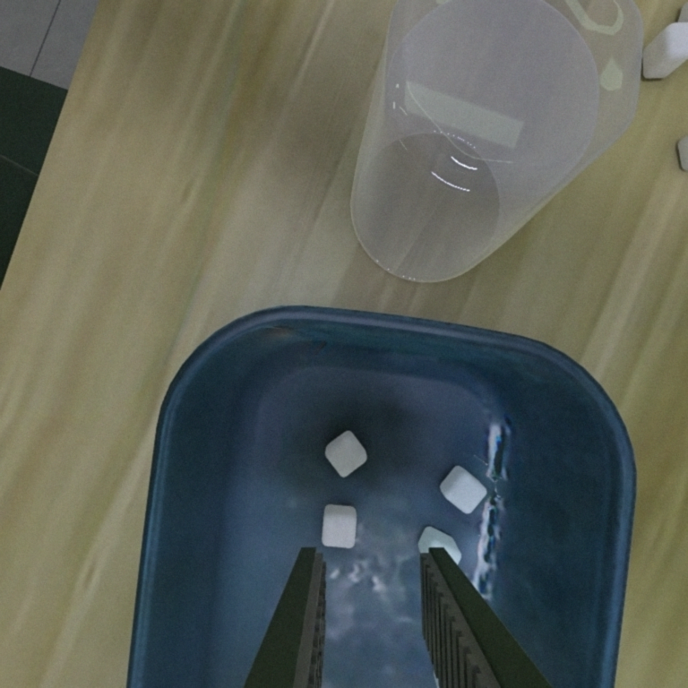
For this image, determine the depth of the point at x=161, y=588. Use mm. Digits only.
Answer: 122
I want to know how far the clear cup at x=530, y=81 is from the point at x=24, y=341. Use mm. Digits only.
Answer: 246
how far apart the white sugar cube at x=344, y=449 and the point at x=229, y=194
Use mm. Digits only.
Answer: 144
Measure the point at x=107, y=492 to the point at x=50, y=295, straight line. Use mm. Digits only.
Answer: 110
Estimate the distance that separates the point at x=161, y=588 and the point at x=101, y=502. Use mm. Digits only.
Answer: 87
Check whether the distance from the camera to the white sugar cube at x=344, y=449 is below 400 millimeters. Write 1 for yes and 0 for no.
Answer: 1
Distance from camera: which is greater, the clear cup at x=530, y=81 or the point at x=382, y=449?
Answer: point at x=382, y=449
How far into the scene is the point at x=107, y=492, counting from the camera in mm? Digits only.
Answer: 180
